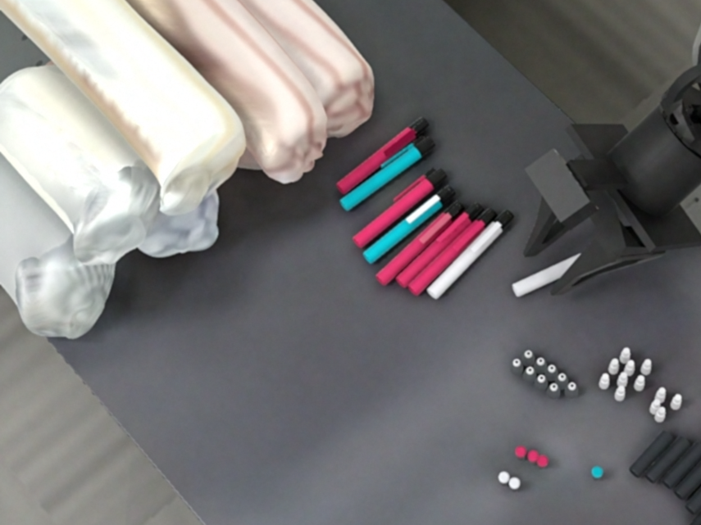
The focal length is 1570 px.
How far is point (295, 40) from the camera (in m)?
1.120
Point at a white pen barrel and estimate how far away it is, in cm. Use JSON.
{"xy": [524, 283], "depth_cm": 109.9}
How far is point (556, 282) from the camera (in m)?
1.110
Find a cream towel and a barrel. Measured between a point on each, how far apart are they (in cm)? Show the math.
Cream towel: pixel (163, 137), depth ≈ 101.4 cm
Barrel: pixel (433, 288), depth ≈ 110.1 cm
Gap in the image plane ≈ 20.3 cm
Depth gap = 110.1 - 101.4 = 8.7 cm
Straight-line distance = sqrt(gap in the image plane^2 + depth gap^2) = sqrt(20.3^2 + 8.7^2) = 22.1 cm
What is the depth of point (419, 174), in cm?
114.9
